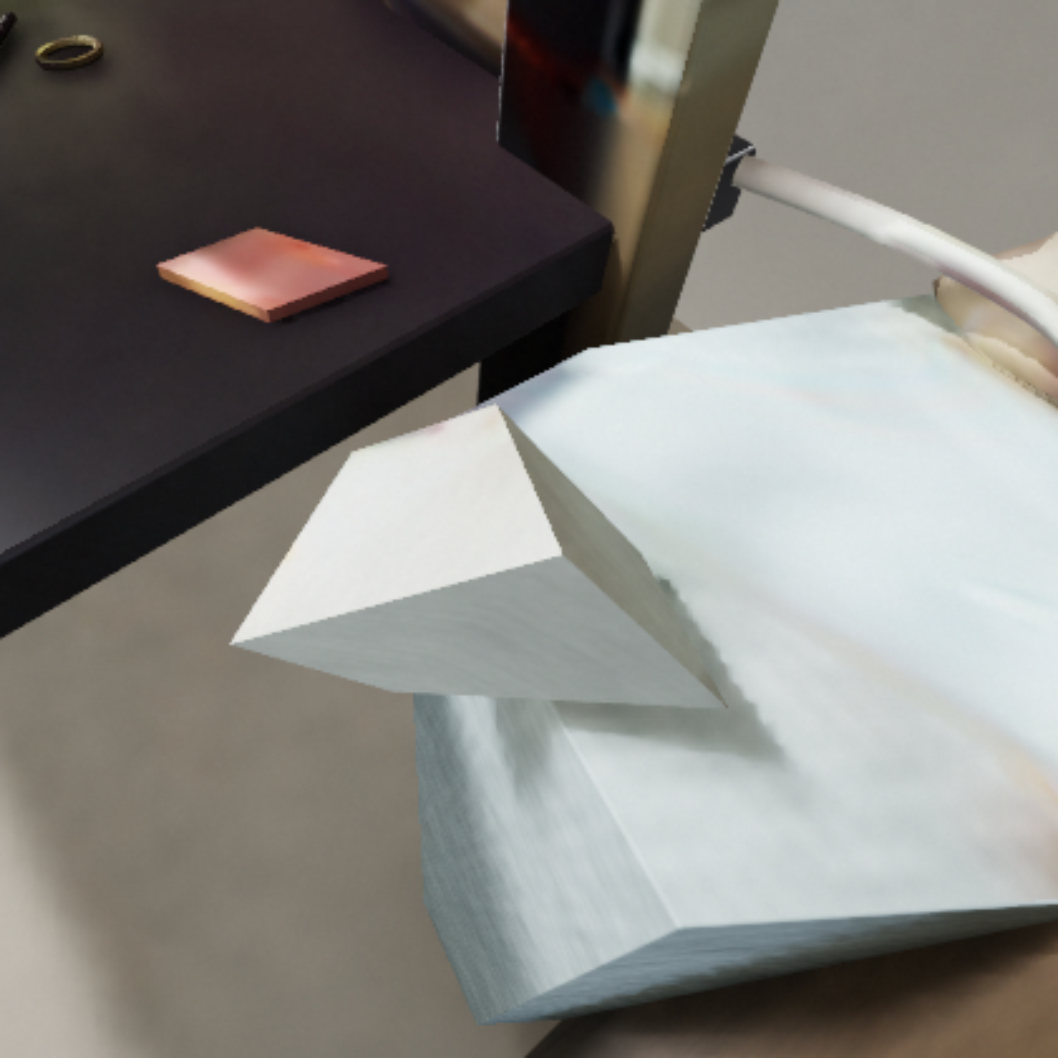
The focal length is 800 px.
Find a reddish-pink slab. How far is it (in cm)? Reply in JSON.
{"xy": [230, 273], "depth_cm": 20.5}
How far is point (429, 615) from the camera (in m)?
0.131
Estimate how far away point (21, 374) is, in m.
0.192
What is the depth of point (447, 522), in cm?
13.2
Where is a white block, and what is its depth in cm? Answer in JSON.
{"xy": [479, 593], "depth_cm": 12.2}
